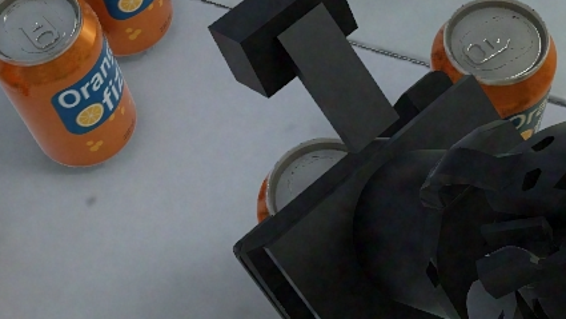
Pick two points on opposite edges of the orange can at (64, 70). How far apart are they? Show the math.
Real size: about 6.5 cm
Edge pixels: (13, 105), (109, 42)
Size in pixels = sqrt((109 - 13)^2 + (105 - 42)^2) = 115 px
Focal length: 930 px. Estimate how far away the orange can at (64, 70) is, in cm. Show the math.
Depth = focal length * real size / size in pixels = 930 * 6.5 / 115 = 52.6 cm
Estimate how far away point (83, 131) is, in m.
0.55
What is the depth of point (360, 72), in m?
0.32
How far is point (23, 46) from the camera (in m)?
0.50
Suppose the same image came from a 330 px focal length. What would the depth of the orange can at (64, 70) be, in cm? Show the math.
Depth = focal length * real size / size in pixels = 330 * 6.5 / 115 = 18.7 cm
